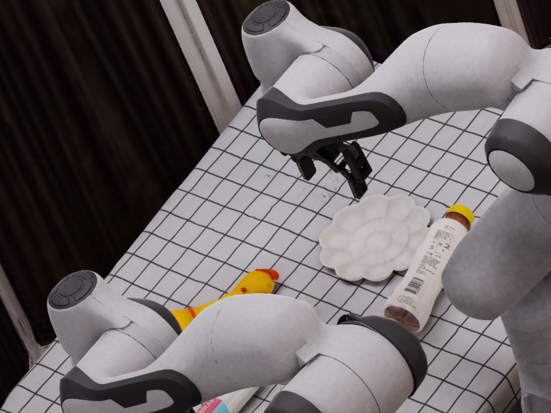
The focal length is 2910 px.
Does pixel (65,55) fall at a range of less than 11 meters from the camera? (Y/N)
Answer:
Y.
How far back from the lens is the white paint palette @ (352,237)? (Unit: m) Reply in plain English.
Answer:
Somewhere near 4.41 meters.
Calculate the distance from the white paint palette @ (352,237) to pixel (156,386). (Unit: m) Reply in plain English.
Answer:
I get 0.99 meters.
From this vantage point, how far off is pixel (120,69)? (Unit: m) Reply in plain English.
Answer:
I'd say 4.74 meters.
